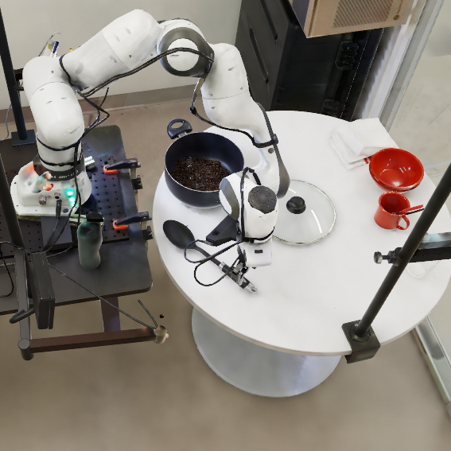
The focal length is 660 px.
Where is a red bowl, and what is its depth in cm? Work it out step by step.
Pixel: (392, 163)
Endpoints: (370, 160), (423, 177)
Size in pixels = sqrt((423 - 370)**2 + (177 - 160)**2) = 56 px
Real size ~ 16.2 cm
Depth = focal length * real size / size in pixels = 660 * 16.2 / 56 = 190.9 cm
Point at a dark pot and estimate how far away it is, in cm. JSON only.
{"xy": [224, 149], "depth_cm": 209.6}
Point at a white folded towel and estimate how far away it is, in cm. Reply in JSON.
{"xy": [357, 140], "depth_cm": 212.0}
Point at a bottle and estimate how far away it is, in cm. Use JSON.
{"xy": [89, 248], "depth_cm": 165.3}
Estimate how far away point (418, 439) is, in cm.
233.4
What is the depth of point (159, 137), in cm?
320.2
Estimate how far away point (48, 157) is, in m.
1.644
